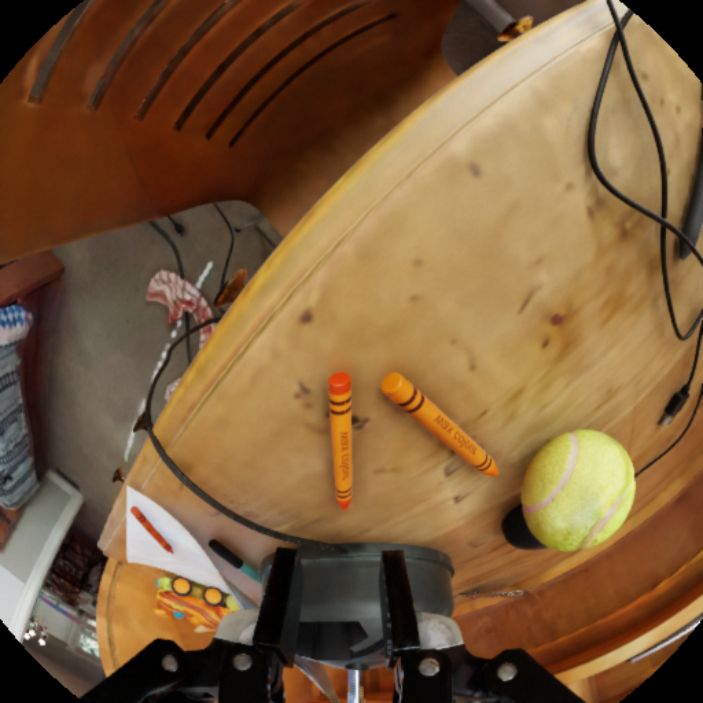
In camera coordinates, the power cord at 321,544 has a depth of 161 mm.
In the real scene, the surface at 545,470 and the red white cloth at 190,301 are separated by 948 mm, point to point.
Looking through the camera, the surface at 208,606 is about 257 mm away.
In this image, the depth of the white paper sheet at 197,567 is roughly 238 mm.
